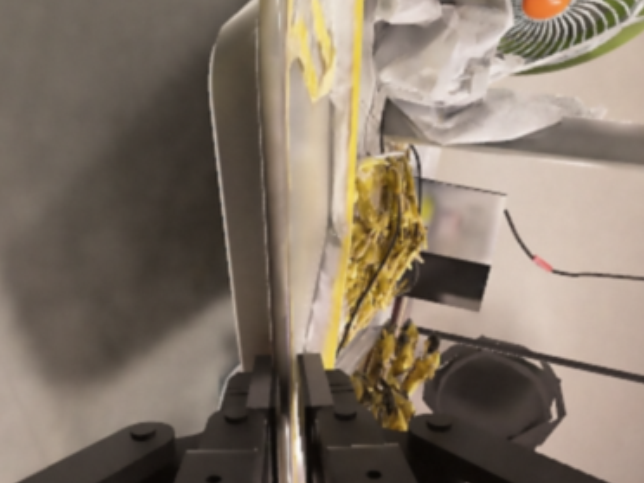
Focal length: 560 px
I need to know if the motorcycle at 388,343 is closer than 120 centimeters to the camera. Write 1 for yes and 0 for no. 1
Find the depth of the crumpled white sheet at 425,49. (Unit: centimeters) about 49 centimeters
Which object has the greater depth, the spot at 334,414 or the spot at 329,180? the spot at 329,180
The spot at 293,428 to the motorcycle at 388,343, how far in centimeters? about 58 centimeters
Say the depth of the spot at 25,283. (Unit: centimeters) about 17 centimeters
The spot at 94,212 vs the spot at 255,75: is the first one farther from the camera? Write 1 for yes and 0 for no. 1
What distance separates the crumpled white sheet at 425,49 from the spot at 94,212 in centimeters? about 37 centimeters
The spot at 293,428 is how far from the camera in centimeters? about 16 centimeters
